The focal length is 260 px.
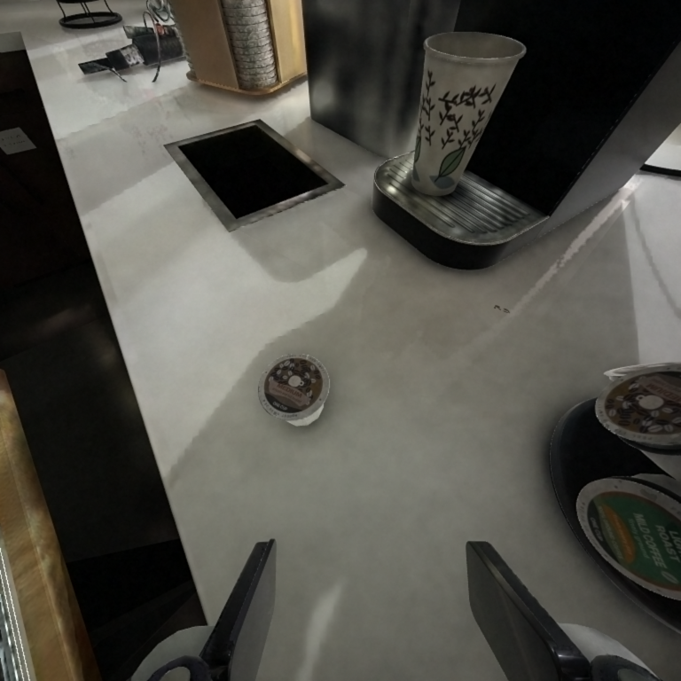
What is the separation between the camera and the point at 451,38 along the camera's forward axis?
0.251 meters

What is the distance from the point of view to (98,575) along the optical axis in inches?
14.72

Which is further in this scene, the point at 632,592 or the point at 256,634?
the point at 632,592

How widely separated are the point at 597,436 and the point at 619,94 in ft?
0.898

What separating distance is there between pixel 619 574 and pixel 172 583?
2.144 feet

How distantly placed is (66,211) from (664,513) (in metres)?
2.018

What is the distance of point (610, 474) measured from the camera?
0.589 ft

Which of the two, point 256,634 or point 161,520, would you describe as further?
point 161,520

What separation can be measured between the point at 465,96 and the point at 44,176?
1.775 meters

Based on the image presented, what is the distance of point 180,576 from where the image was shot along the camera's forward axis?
1.689 feet

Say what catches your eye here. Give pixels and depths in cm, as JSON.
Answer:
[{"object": "black gadget", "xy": [167, 36], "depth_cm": 68.2}, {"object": "wire mug tree", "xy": [62, 24], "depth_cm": 89.9}, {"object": "white patterned paper cup", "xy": [464, 58], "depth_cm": 20.8}, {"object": "white coffee pod", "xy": [290, 379], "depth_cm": 18.8}]

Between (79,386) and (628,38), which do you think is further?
(79,386)

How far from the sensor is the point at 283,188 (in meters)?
0.727

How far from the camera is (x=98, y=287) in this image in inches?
57.20

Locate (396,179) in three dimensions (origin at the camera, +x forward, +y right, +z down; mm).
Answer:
(335, 71, -204)

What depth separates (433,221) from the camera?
292 millimetres

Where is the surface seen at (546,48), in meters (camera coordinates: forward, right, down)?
(0.236, 0.184, -0.261)

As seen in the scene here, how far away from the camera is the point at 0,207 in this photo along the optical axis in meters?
1.161
